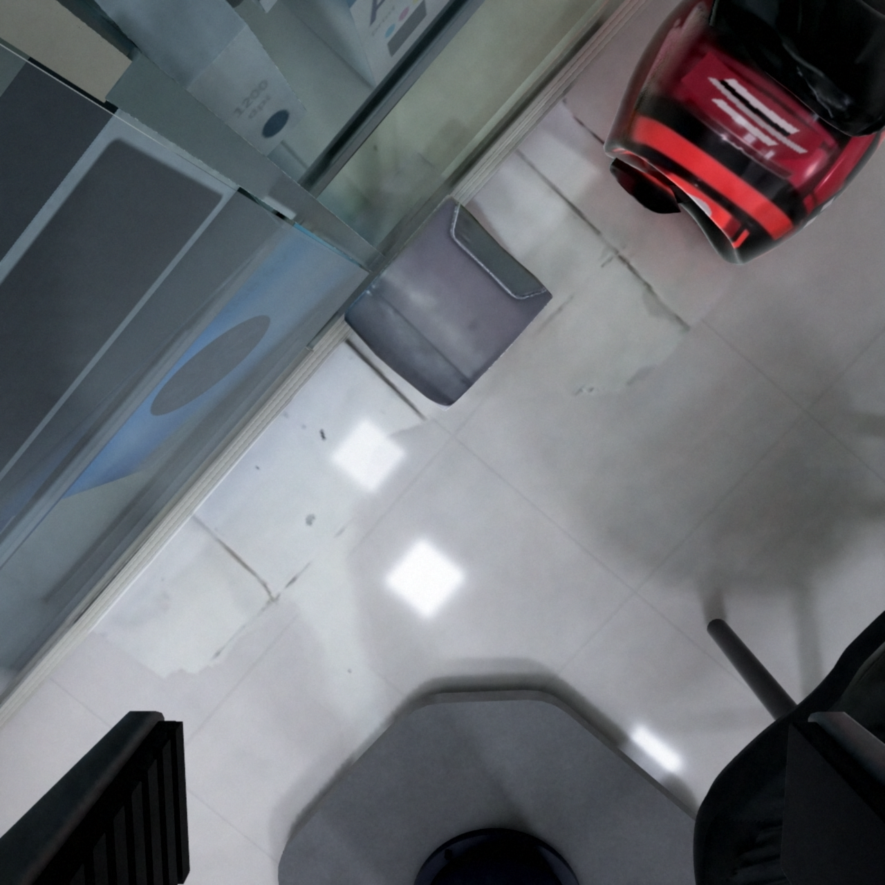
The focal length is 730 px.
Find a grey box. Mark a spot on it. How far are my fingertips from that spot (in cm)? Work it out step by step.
Where the fingertips would meet: pixel (480, 739), depth ≈ 10.5 cm
Grey box: pixel (416, 301), depth ≈ 70.9 cm
Forward = object depth - fingertip depth = 70.9 - 10.5 = 60.4 cm
Right of the fingertips ≈ -3.1 cm
Down from the fingertips ≈ -17.9 cm
Total distance = sqrt(forward^2 + right^2 + down^2) = sqrt(60.4^2 + (-3.1)^2 + (-17.9)^2) = 63.1 cm
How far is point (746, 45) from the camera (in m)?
0.574
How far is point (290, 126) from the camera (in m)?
0.480
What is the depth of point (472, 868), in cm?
85.0
